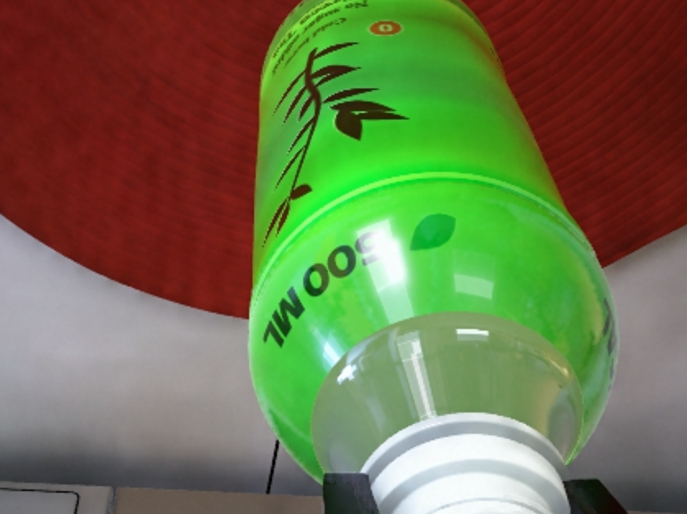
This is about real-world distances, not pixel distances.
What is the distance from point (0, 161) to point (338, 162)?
0.689 feet

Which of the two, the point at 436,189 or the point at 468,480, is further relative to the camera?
the point at 436,189

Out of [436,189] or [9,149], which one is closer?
[436,189]

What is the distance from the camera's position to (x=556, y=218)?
0.189 metres

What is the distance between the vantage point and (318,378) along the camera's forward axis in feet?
0.581

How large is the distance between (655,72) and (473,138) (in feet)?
0.636

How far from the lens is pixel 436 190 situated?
0.600 feet

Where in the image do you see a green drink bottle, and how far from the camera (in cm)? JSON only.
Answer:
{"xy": [450, 311], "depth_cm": 17.1}

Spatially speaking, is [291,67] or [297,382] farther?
[291,67]

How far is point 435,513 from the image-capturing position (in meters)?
0.148

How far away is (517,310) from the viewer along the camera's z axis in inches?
6.81

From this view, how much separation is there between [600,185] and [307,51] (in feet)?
0.554

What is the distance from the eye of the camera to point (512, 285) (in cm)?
17.4

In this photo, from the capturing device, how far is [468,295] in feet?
0.564

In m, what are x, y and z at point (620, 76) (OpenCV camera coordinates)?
(0.094, -0.062, 0.377)

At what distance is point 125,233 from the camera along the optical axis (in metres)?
0.393

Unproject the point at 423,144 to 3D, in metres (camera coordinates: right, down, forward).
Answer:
(0.015, -0.021, 0.201)

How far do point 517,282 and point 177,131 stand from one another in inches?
8.76
